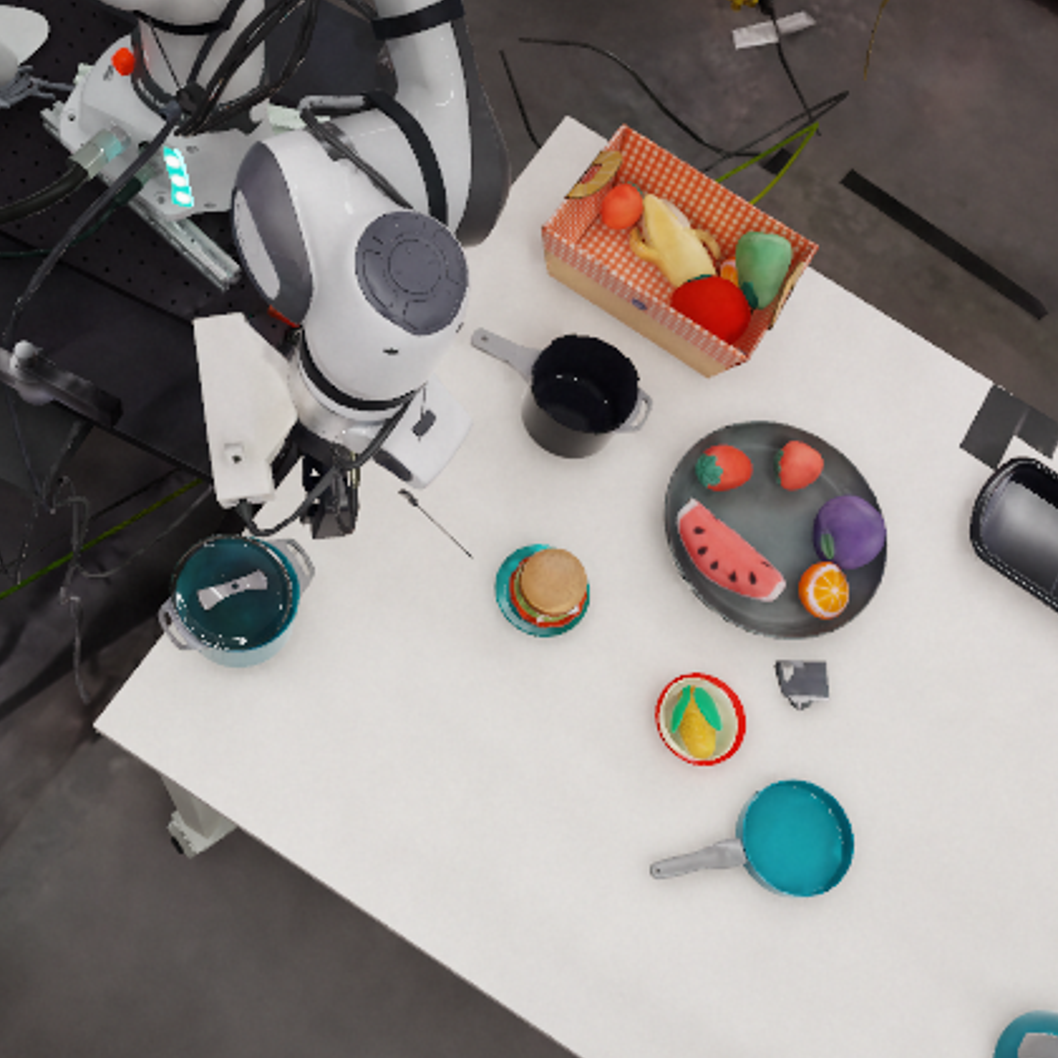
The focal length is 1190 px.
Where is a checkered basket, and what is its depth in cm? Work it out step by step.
Location: (600, 245)
Endpoints: (572, 187), (775, 320)
Apparent span = sqrt((775 - 572)^2 + (320 - 187)^2) = 243 px
Real span ≈ 26.2 cm
Depth = focal length * real span / apparent span = 1190 * 26.2 / 243 = 128.3 cm
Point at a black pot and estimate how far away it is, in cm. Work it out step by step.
Location: (588, 379)
Endpoints: (521, 402), (611, 345)
Apparent span = sqrt((611 - 521)^2 + (402 - 345)^2) = 107 px
Real span ≈ 11.3 cm
Depth = focal length * real span / apparent span = 1190 * 11.3 / 107 = 125.7 cm
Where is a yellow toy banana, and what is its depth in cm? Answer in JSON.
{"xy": [683, 265], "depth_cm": 134.0}
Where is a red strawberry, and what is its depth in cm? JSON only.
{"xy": [736, 467], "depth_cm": 126.4}
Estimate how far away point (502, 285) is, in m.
1.355
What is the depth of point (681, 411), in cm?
133.7
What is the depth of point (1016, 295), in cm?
243.1
